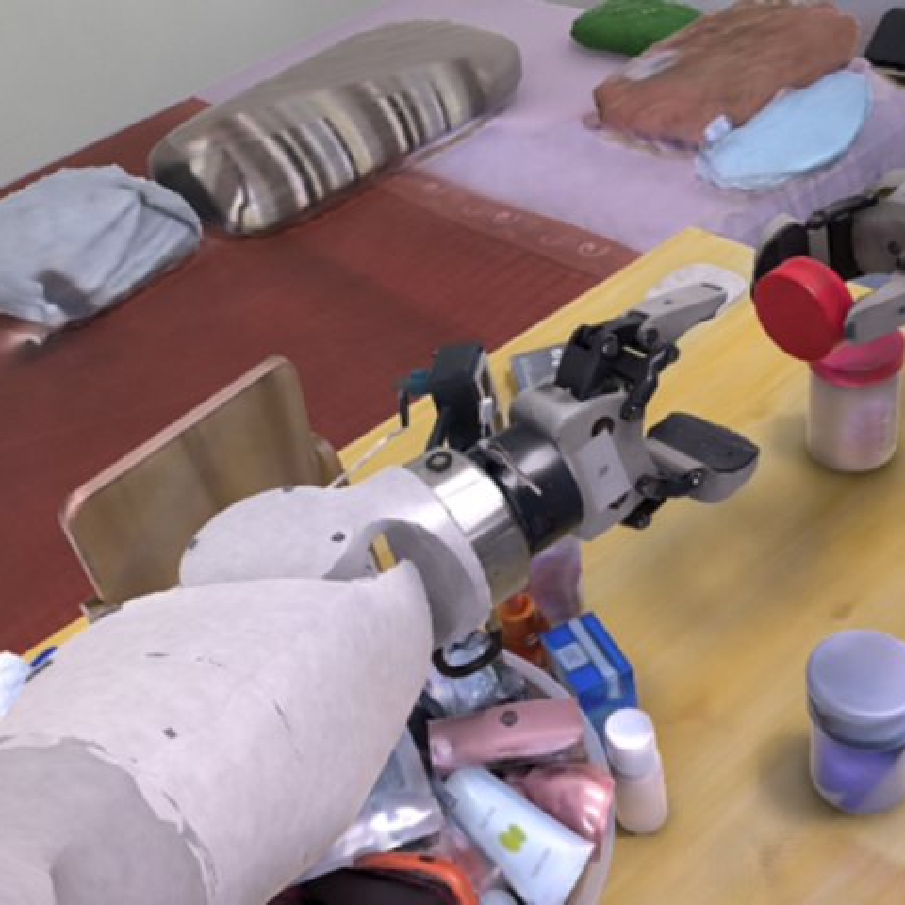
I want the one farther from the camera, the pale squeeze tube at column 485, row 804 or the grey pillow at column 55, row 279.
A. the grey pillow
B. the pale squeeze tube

A. the grey pillow

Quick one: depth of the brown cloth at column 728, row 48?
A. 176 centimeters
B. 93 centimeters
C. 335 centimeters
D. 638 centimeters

A. 176 centimeters

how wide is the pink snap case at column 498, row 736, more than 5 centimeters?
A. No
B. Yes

A. No

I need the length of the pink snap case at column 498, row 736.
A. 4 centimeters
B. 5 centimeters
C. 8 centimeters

C. 8 centimeters

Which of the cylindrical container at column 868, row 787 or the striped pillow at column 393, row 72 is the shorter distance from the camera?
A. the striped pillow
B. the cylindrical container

B. the cylindrical container

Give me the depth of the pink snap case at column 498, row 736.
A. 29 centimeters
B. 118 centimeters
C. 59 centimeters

C. 59 centimeters

